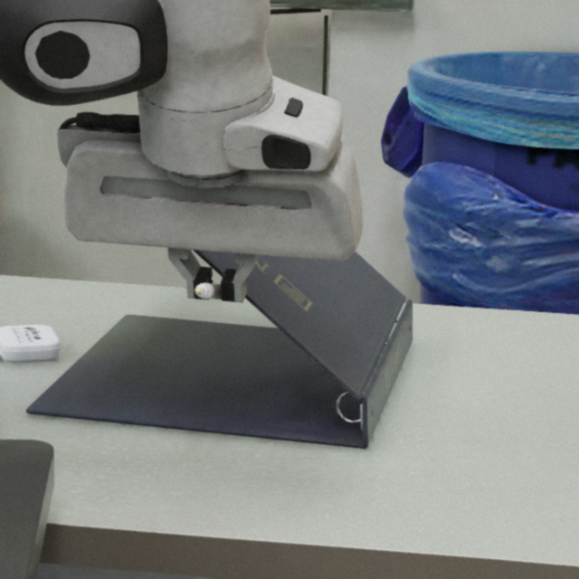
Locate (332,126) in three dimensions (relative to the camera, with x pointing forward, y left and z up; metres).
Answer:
(1.177, -0.028, 0.105)

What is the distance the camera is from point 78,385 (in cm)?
142.7

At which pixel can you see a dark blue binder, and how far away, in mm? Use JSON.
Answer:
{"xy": [352, 362], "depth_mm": 1357}

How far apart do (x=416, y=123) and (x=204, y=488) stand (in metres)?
1.55

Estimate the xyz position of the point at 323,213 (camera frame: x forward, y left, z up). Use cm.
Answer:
(120.0, -2.2, 4.9)

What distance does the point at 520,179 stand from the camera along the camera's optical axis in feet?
8.11

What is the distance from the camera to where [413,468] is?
4.216ft

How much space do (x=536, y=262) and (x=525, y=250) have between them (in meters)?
0.02

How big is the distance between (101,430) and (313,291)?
20.2 cm

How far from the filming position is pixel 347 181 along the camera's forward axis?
1194mm

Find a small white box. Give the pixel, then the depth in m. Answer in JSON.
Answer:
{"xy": [25, 342], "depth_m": 1.494}

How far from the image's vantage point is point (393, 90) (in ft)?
9.77

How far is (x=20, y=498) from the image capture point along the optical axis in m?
1.05

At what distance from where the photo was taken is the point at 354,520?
118.5 cm

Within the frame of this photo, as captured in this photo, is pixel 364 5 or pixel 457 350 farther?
pixel 364 5

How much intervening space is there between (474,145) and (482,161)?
2.6 cm

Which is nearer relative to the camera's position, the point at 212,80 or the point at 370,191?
the point at 212,80

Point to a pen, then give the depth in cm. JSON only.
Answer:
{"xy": [202, 289], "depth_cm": 121.4}

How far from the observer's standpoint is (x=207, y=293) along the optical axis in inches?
48.17

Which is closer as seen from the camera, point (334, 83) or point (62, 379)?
point (62, 379)
